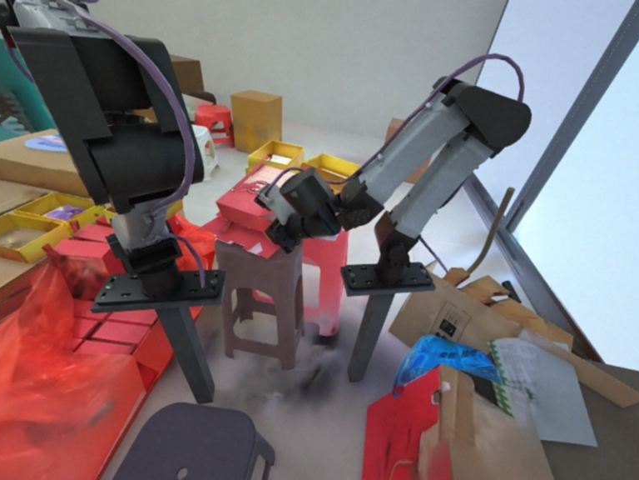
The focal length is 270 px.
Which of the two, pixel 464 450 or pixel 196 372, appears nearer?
pixel 464 450

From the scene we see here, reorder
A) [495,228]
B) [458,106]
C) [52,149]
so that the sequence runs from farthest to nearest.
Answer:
[52,149] → [495,228] → [458,106]

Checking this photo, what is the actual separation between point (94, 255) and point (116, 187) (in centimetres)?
69.6

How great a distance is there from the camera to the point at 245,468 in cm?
49.6

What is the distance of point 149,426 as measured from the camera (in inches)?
21.32

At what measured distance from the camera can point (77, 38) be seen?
0.733 feet

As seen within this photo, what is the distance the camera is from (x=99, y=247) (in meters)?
0.81

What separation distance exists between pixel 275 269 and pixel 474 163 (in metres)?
0.47

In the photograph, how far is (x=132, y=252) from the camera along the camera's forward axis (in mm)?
440

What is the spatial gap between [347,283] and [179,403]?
41.6 centimetres

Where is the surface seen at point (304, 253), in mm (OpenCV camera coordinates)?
(-34, 41, 838)

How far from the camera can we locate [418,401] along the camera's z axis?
0.61 meters

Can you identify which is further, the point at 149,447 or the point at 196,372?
the point at 196,372

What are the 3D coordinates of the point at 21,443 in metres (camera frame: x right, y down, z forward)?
(-0.586, 0.405, 0.595)

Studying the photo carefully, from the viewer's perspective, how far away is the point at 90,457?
24.66 inches

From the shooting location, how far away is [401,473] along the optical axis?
55.0cm

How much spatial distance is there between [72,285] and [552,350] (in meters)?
1.33
